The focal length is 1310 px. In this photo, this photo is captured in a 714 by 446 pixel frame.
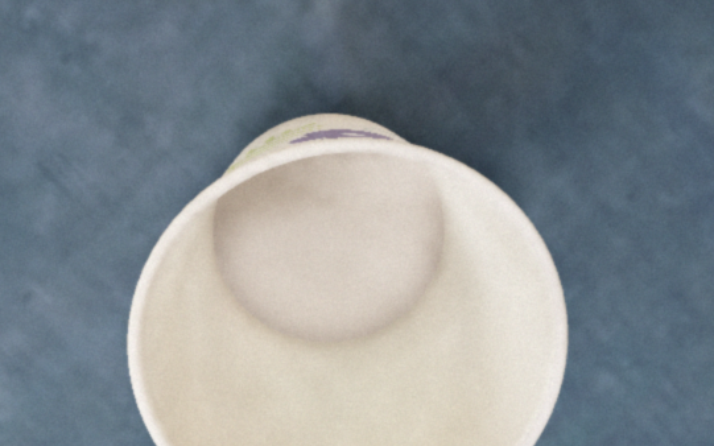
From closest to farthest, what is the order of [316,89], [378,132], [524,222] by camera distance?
1. [524,222]
2. [378,132]
3. [316,89]

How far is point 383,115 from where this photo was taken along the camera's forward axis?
29.9 centimetres

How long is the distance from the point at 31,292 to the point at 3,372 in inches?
0.86

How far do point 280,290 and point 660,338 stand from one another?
0.299ft

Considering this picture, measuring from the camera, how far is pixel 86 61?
0.291 meters

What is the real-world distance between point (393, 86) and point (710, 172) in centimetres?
7.5

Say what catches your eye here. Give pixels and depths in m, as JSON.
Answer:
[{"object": "paper cup", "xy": [357, 356], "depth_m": 0.297}]

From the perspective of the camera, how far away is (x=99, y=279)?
0.304 m

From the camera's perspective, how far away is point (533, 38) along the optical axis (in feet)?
0.973

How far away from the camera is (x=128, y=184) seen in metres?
0.299

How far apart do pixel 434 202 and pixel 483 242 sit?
3.6 centimetres

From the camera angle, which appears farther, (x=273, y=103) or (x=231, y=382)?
(x=273, y=103)

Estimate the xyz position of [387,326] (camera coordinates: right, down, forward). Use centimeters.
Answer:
(0.7, 2.4, 30.5)

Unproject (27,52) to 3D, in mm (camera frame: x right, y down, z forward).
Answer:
(-74, -39, 290)

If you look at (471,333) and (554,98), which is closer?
(471,333)

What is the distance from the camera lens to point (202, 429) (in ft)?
0.794

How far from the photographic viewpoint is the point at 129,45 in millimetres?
291

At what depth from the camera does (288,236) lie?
0.980 feet
